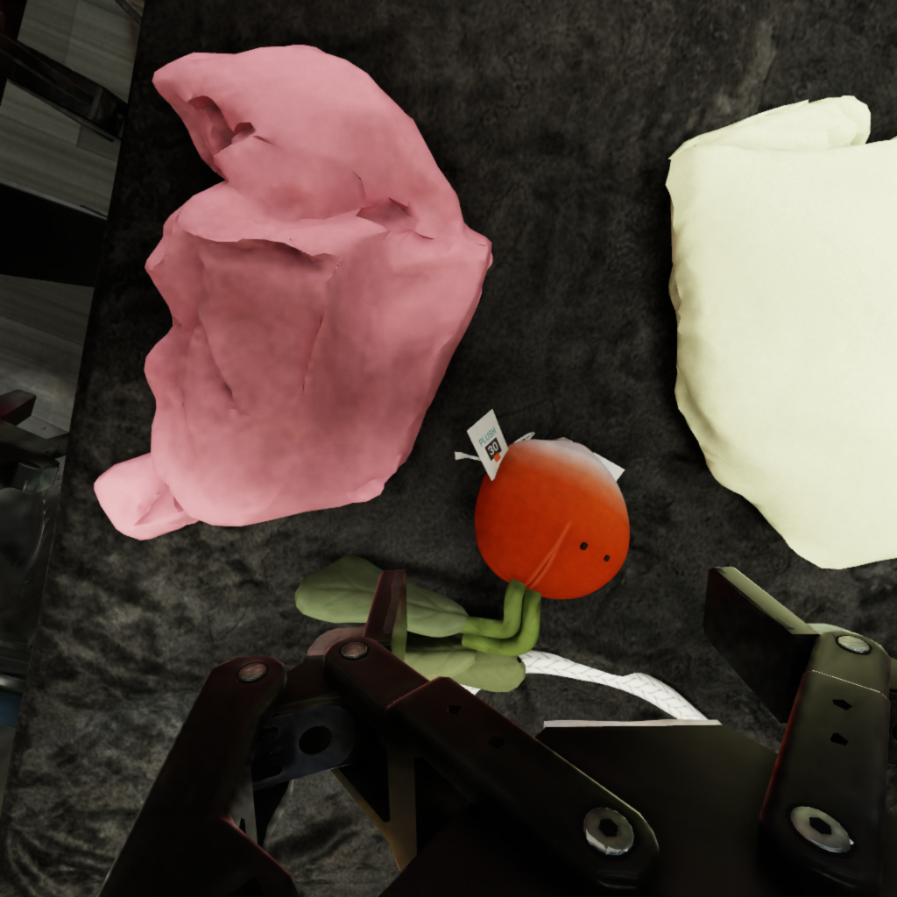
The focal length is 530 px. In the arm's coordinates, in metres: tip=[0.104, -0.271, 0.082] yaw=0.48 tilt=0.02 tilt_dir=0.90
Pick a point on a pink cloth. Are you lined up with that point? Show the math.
Pink cloth: pixel (370, 322)
Where the gripper would land: (512, 504)
Offset right in the picture ≈ -0.060 m
Offset up in the picture ≈ 0.079 m
Picture right, in the arm's axes = (cos(yaw), sin(yaw)) = (cos(0.48), sin(0.48)) = (0.887, 0.462)
Picture up, in the arm's axes = (-sin(yaw), cos(yaw)) = (-0.462, 0.887)
Move = offset right × picture right + offset up × picture up = -0.060 × (0.887, 0.462) + 0.079 × (-0.462, 0.887) = (-0.090, 0.042) m
Target = tip + move = (0.104, -0.271) + (-0.090, 0.042) = (0.014, -0.229) m
Length of the move = √((-0.090)² + 0.042²) = 0.099 m
Lined up (within 0.02 m)? 0.099 ≥ 0.02, so no
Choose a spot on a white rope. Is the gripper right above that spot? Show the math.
White rope: pixel (642, 686)
Where the gripper would land: (512, 504)
Offset right in the picture ≈ 0.083 m
Offset up in the picture ≈ -0.126 m
Picture right, in the arm's axes = (cos(yaw), sin(yaw)) = (cos(0.48), sin(0.48)) = (0.887, 0.462)
Picture up, in the arm's axes = (-sin(yaw), cos(yaw)) = (-0.462, 0.887)
Move = offset right × picture right + offset up × picture up = 0.083 × (0.887, 0.462) + (-0.126) × (-0.462, 0.887) = (0.132, -0.073) m
Target = tip + move = (0.104, -0.271) + (0.132, -0.073) = (0.236, -0.344) m
Length of the move = √(0.132² + (-0.073)²) = 0.151 m
Lined up (within 0.02 m)? 0.151 ≥ 0.02, so no
